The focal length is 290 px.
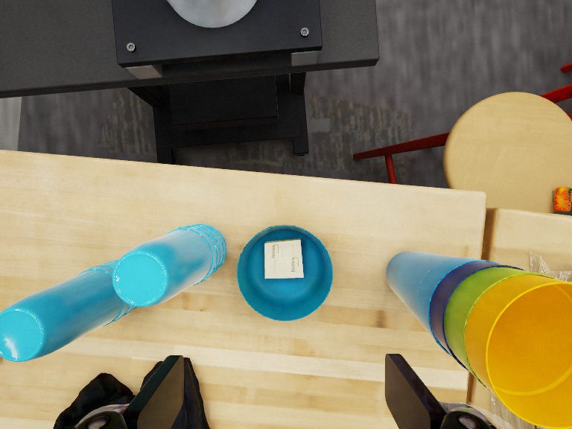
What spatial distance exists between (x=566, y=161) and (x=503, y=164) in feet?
0.45

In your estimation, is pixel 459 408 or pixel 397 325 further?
pixel 397 325

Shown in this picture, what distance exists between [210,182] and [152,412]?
345 millimetres

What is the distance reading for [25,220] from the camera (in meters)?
0.42

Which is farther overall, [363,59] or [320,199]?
[363,59]

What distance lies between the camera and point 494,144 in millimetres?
639

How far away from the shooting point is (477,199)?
41.0cm

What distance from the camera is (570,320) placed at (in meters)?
0.22

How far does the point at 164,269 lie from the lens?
0.798 ft

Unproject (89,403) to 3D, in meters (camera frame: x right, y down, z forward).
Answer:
(-0.266, 0.256, 0.387)

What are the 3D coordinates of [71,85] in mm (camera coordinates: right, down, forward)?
(-352, -212, 468)

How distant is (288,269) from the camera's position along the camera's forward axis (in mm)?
380

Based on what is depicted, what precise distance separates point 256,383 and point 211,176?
0.31 m

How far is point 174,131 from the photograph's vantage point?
4.161ft

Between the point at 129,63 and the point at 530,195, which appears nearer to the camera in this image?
the point at 129,63

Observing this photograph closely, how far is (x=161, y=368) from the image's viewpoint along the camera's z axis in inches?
4.27

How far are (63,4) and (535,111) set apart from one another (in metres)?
0.94

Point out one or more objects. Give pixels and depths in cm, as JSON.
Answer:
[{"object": "green tumbler", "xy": [459, 307], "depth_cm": 21.7}, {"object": "navy tumbler", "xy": [437, 312], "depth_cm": 24.3}]
